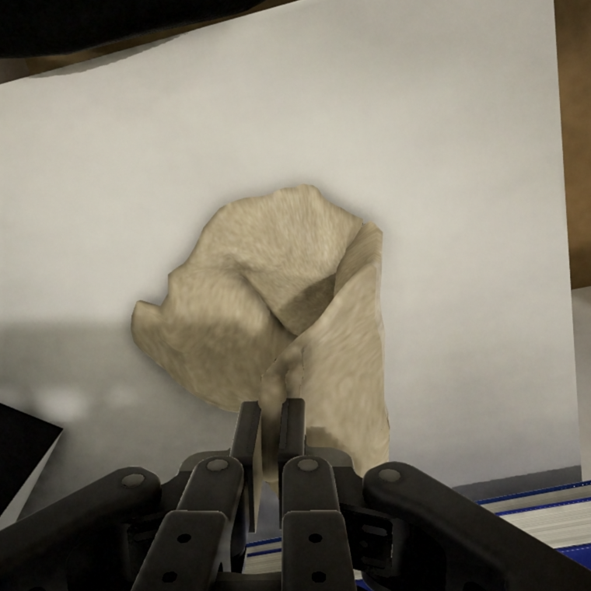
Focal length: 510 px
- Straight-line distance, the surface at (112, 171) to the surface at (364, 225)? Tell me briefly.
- approx 12.2 cm
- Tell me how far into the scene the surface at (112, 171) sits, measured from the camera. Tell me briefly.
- I'd estimate 24.4 cm.
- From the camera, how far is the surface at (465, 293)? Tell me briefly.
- It's about 26.3 cm away.
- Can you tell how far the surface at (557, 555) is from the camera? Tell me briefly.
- Depth: 9.0 cm.
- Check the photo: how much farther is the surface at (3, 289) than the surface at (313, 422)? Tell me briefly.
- Close to 8.9 cm.
